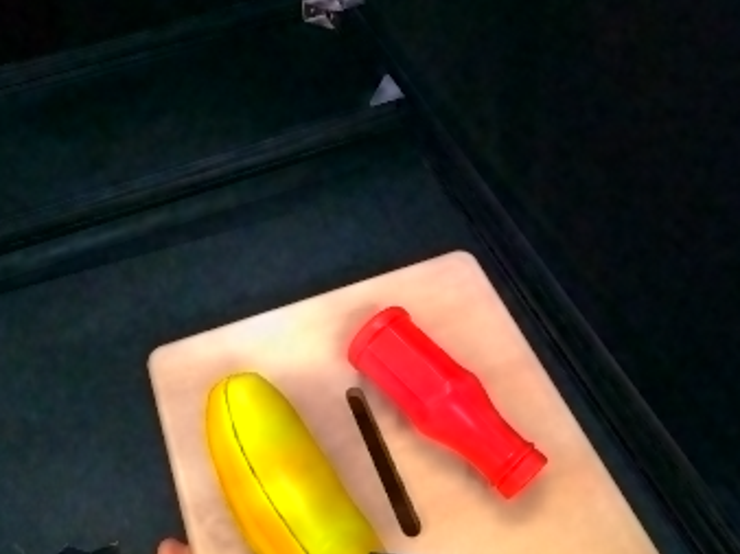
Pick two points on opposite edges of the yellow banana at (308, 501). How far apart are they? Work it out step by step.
True size ≈ 3.4 cm
Endpoints: (249, 540), (341, 480)
Size in the image = sqrt((341 - 249)^2 + (540 - 480)^2) = 110 px
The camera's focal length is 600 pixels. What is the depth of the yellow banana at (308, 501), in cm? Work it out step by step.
Distance = focal length * true size / size in the image = 600 * 3.4 / 110 = 18.5 cm
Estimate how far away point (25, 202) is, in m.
0.448
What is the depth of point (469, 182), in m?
0.418
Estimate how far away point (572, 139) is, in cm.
31.9
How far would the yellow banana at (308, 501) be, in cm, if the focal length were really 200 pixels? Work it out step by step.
Distance = focal length * true size / size in the image = 200 * 3.4 / 110 = 6.2 cm
